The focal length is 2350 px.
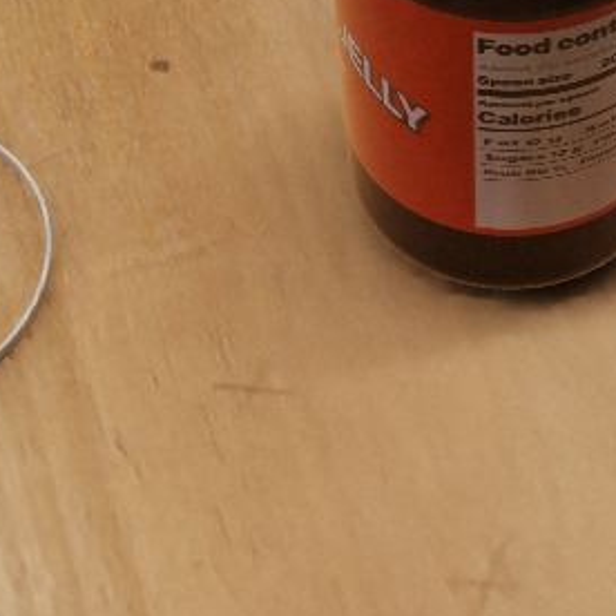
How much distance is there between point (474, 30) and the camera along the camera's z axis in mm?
429

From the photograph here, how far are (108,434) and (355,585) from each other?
6.3 cm

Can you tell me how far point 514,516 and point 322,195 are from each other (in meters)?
0.091

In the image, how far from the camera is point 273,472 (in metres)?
0.487

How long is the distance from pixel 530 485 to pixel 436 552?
24 mm

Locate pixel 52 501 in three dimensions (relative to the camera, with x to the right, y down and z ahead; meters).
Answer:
(-0.053, 0.040, 0.487)

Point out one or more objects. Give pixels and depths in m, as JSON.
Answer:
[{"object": "dark jar", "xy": [492, 61], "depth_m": 0.435}]

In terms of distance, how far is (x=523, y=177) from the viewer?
46.5 centimetres

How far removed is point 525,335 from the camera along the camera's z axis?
50.0cm

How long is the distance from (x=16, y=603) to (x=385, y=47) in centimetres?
13.4

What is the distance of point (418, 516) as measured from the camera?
47.9cm

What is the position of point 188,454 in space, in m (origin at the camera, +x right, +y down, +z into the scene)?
(-0.025, 0.030, 0.490)

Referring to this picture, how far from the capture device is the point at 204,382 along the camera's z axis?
0.499 meters

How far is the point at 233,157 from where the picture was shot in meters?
0.531

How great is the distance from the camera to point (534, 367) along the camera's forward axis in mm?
496
